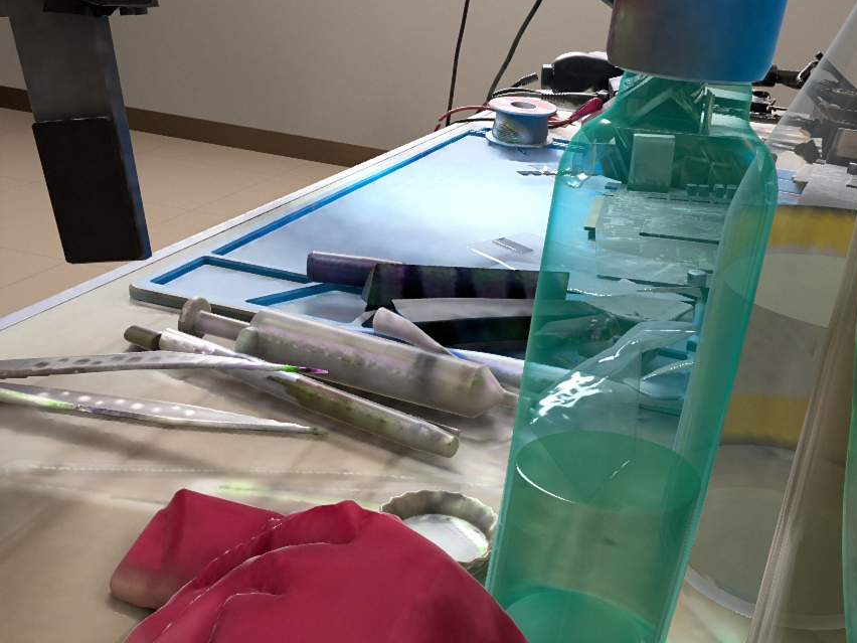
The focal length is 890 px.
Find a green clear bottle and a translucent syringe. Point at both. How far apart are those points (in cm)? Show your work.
Green clear bottle: pixel (614, 555), depth: about 16.4 cm
Translucent syringe: pixel (362, 362), depth: about 28.7 cm
Difference across the image: about 7.4 cm
Depth difference = 28.7 - 16.4 = 12.3 cm
Distance = sqrt(difference across the image^2 + depth difference^2) = sqrt(7.4^2 + 12.3^2) = 14.4 cm
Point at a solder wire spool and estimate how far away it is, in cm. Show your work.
Position in the image: (518, 127)
Opposite edges: (494, 122), (547, 128)
Apparent size = sqrt((547 - 494)^2 + (128 - 122)^2) = 53 px
Actual size: about 4.3 cm
Depth = focal length * actual size / apparent size = 890 * 4.3 / 53 = 72.2 cm
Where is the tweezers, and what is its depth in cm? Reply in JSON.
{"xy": [100, 405], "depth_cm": 26.7}
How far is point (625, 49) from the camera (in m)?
0.14
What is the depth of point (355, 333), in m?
0.29
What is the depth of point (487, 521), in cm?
22.7
